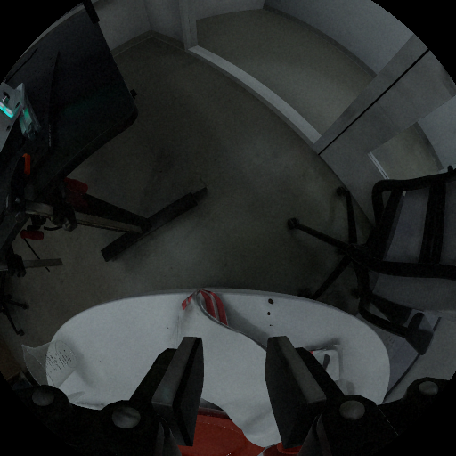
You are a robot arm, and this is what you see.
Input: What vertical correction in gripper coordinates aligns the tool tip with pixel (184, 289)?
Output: 0.8 inches down
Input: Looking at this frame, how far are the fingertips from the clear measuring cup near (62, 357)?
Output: 13.7 inches
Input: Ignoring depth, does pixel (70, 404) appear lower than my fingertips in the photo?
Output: yes
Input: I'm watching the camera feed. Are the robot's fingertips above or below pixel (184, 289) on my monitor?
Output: below
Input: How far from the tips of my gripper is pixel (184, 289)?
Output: 7.7 inches
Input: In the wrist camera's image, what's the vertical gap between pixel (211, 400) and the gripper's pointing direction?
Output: 7.9 inches down
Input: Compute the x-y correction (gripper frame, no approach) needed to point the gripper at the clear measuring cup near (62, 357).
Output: 11.1 inches left and 6.3 inches down
